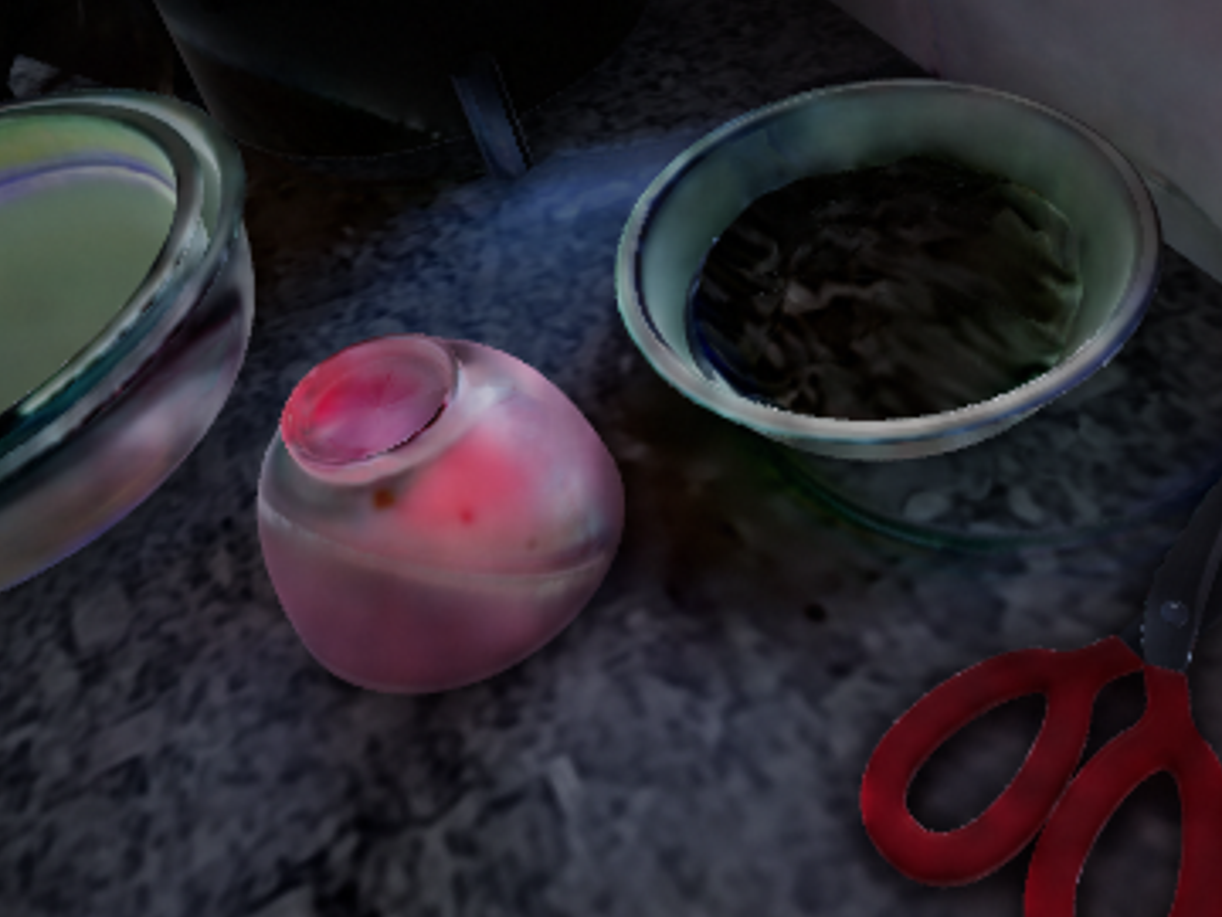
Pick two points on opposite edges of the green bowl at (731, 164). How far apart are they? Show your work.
True size ~ 18.3 cm
Edge pixels: (621, 314), (1160, 224)
Size in pixels = sqrt((1160 - 621)**2 + (314 - 224)**2) = 546 px
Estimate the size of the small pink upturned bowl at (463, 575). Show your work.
True size ~ 11.5 cm
Edge pixels: (353, 343), (513, 664)
Size in pixels = sqrt((513 - 353)**2 + (664 - 343)**2) = 359 px
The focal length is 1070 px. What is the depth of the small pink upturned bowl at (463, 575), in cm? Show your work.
Depth = focal length * true size / size in pixels = 1070 * 11.5 / 359 = 34.3 cm
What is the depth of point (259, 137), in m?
0.525
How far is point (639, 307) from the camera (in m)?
0.364
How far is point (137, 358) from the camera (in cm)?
34.5
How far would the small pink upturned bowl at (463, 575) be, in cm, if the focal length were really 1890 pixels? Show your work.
Depth = focal length * true size / size in pixels = 1890 * 11.5 / 359 = 60.5 cm
